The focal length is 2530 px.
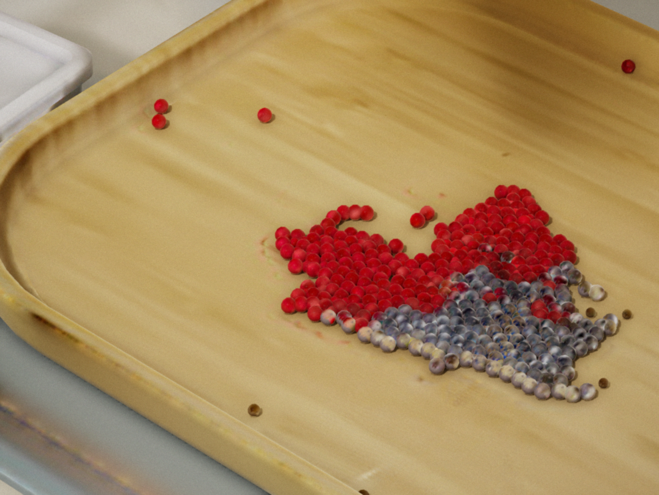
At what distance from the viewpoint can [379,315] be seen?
2.149 ft

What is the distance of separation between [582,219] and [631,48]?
0.248ft

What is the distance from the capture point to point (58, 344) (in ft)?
2.11

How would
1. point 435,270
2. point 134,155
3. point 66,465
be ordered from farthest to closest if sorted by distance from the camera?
point 134,155 → point 435,270 → point 66,465

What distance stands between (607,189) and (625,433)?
0.10 m

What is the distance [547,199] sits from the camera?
69.9 cm

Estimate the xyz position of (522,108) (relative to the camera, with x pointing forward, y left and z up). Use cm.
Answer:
(73.3, -5.6, 4.0)

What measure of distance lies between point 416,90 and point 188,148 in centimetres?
7.1

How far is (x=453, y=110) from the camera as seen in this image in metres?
0.73

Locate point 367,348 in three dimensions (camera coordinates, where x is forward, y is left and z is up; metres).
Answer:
(0.651, -0.010, -0.026)

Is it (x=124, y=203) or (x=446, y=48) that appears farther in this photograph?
(x=446, y=48)

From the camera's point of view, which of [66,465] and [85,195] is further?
[85,195]

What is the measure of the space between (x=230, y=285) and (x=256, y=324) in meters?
0.02

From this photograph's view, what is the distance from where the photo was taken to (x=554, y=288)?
665 mm

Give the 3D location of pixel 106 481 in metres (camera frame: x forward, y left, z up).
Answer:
(0.622, 0.055, -0.057)

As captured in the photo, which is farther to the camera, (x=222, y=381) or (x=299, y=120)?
(x=299, y=120)

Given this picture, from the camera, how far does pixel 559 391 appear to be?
0.63m

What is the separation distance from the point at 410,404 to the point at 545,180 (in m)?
0.10

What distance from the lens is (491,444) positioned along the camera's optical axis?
0.62 meters

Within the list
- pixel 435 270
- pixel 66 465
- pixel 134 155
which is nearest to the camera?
pixel 66 465

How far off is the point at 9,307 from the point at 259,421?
0.07 metres

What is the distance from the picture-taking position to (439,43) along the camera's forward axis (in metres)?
0.76

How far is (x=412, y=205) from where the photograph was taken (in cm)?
69.7
